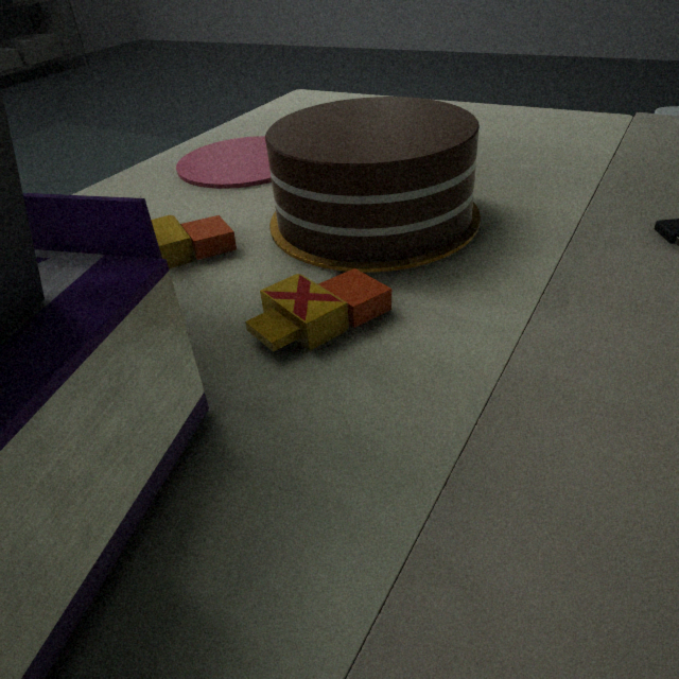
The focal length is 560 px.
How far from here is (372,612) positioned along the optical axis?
0.185 meters

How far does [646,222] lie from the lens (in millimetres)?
382

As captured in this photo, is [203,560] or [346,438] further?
[346,438]

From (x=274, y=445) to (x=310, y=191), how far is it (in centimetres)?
16.5

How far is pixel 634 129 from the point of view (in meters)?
0.527

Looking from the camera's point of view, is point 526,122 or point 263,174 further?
point 526,122

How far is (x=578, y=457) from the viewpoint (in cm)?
22.8

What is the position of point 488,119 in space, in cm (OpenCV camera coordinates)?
(15.4, -22.8, 58.3)

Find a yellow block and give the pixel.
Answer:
(305, 312)

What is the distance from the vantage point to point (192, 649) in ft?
0.588

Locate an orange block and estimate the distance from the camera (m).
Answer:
[362,289], 0.312 m

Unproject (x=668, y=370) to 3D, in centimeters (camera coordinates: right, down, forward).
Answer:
(15.5, 1.5, 26.5)

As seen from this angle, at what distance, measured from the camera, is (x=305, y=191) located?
0.342 metres

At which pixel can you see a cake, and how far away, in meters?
[414, 193], 0.331 meters

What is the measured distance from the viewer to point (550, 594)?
18.5 centimetres

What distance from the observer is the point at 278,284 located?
1.037 feet

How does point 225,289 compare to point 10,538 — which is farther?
point 225,289

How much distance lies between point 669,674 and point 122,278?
0.217m

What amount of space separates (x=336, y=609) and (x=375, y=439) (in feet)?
0.248

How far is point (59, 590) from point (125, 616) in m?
0.025
